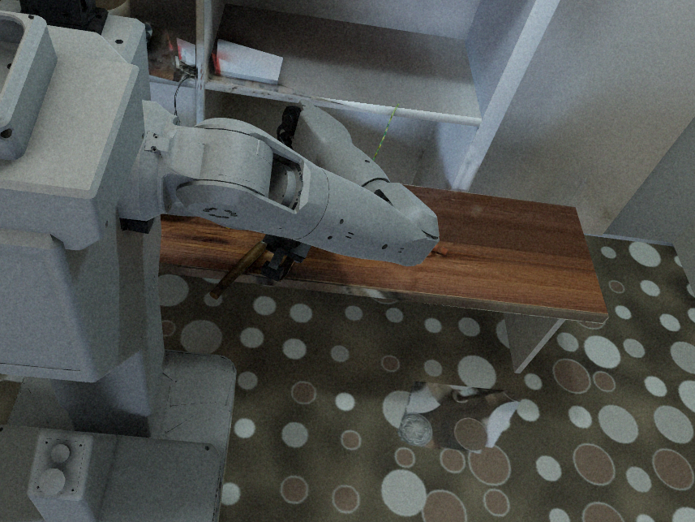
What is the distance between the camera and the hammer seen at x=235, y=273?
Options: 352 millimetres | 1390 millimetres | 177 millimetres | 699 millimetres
1390 millimetres
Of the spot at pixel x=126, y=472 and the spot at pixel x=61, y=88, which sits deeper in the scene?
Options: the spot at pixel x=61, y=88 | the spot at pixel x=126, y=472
the spot at pixel x=126, y=472
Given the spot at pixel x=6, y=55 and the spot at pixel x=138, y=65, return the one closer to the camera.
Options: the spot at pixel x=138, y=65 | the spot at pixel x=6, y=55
the spot at pixel x=6, y=55
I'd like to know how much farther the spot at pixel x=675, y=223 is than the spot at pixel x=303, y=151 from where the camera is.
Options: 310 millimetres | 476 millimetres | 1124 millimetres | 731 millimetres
1124 millimetres
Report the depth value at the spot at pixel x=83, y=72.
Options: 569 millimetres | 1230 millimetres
569 millimetres
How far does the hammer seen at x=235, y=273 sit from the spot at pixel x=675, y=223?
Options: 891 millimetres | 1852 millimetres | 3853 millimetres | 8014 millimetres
1852 millimetres
